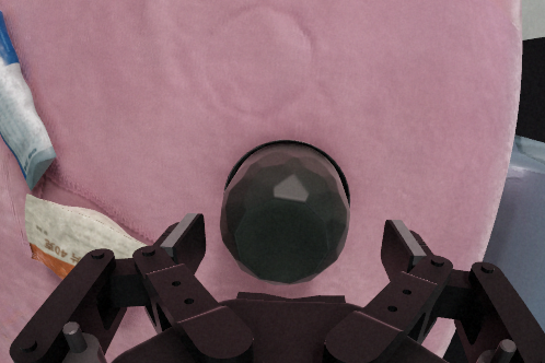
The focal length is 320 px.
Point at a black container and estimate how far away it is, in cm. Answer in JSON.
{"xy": [262, 212], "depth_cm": 14.8}
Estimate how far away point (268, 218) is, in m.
0.15
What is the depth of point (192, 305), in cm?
7.2
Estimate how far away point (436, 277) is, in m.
0.09
